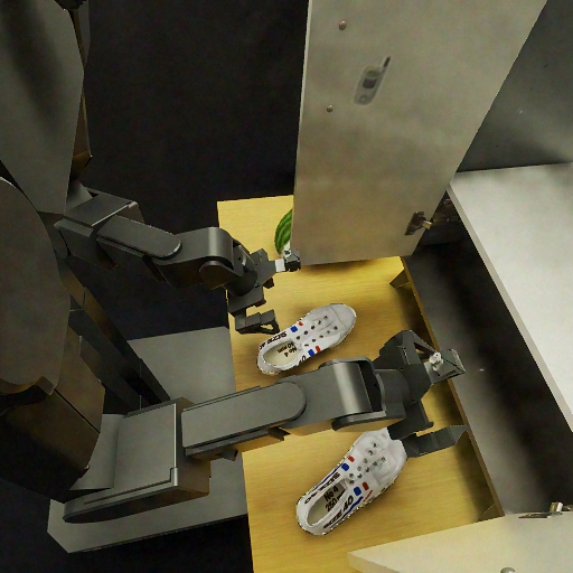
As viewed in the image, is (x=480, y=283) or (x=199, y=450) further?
(x=480, y=283)

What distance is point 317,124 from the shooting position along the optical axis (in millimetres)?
512

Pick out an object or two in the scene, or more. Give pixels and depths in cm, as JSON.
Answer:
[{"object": "white canvas sneaker", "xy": [307, 335], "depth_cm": 82.2}]

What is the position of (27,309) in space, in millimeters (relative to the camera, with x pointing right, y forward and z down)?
(-148, 220, 13)

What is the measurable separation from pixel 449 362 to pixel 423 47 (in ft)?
1.175

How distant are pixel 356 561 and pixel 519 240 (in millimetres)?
506

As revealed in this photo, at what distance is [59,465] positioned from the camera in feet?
1.126

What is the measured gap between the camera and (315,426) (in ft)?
1.411

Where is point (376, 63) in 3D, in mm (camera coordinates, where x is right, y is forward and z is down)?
(106, 452, -262)

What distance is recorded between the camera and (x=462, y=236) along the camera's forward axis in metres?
0.836

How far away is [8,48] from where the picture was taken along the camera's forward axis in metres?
0.254

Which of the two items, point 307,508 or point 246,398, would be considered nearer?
point 246,398

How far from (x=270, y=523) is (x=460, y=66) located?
74.8 centimetres

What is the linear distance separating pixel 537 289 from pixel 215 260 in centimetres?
45.5

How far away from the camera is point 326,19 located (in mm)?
405

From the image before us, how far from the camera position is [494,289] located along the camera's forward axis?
785mm

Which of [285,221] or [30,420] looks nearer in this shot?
[30,420]

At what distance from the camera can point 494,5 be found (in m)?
0.416
